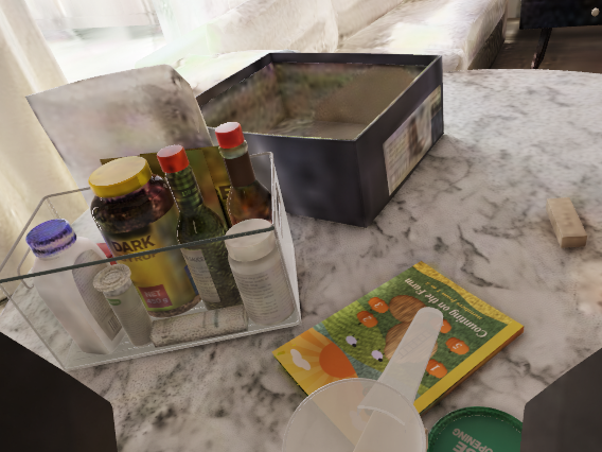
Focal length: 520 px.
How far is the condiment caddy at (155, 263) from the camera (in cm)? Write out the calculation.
Actual span ~ 25.6 cm
Opposite edges: (5, 294), (291, 237)
Span in pixels = sqrt((291 - 5)**2 + (294 - 237)**2) = 292 px
Distance from the camera = focal length * actual span / span in pixels = 520 * 25.6 / 292 = 45.6 cm
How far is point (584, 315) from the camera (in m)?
0.48
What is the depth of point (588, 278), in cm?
51.7
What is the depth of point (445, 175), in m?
0.71
